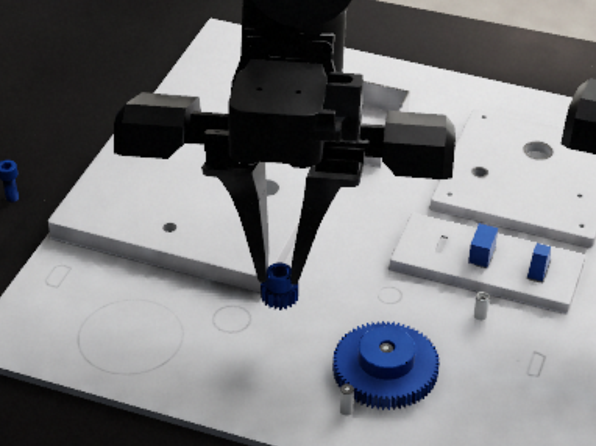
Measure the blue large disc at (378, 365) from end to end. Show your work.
Real size ~ 6.3 cm
Endpoints: (332, 365), (439, 365)
Size in pixels = 439 - 332 = 107 px
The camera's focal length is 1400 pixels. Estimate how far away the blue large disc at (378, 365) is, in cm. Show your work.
Depth = focal length * real size / size in pixels = 1400 * 6.3 / 107 = 82.4 cm
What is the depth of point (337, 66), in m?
0.761
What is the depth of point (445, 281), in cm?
88.2
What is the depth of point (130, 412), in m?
0.806
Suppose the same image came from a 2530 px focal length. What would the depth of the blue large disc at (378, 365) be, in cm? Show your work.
Depth = focal length * real size / size in pixels = 2530 * 6.3 / 107 = 149.0 cm
